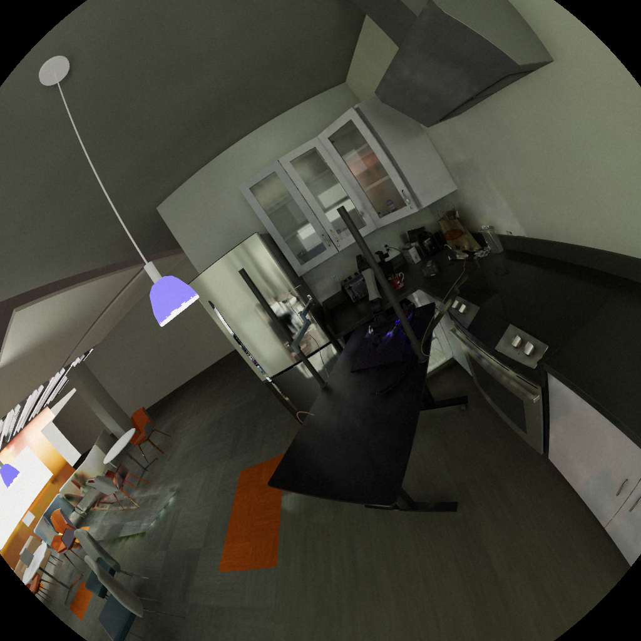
Query: Work out how far the cabinet door at (290, 238) is from the camera's viewpoint. Use m.
Result: Close to 2.03 m.
Query: Depth estimate for the black appliance at (433, 249), please. Use m.
Result: Looks like 2.15 m.
Query: Need depth of pixel (430, 330) from the camera. Use m.
Result: 1.19 m from the camera.
Query: Let me know the depth of pixel (282, 327). Use m.
Result: Roughly 1.34 m from the viewpoint.
Query: How far is pixel (219, 226) from me, looking through this camera, in m?
Result: Looks like 2.28 m.
